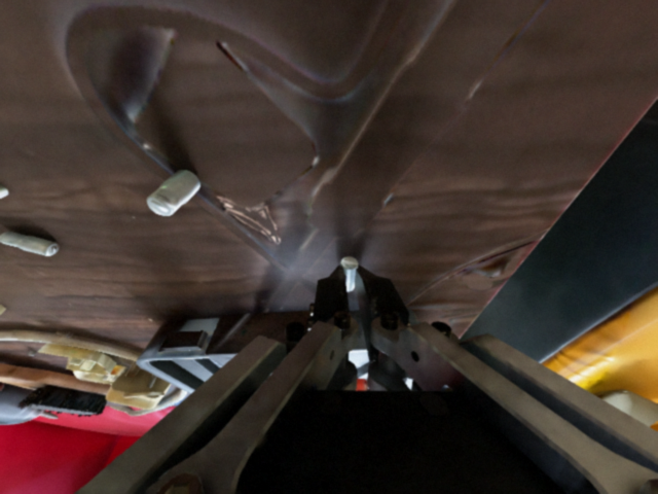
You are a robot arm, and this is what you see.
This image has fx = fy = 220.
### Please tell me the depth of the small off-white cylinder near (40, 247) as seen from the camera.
0.115 m

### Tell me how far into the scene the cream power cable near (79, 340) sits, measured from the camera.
0.192 m

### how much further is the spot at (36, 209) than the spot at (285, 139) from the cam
0.022 m

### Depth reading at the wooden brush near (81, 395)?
0.264 m

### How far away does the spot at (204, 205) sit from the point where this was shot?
0.105 m

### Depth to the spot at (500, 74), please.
0.071 m

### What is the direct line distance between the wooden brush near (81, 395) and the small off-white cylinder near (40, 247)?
0.277 m

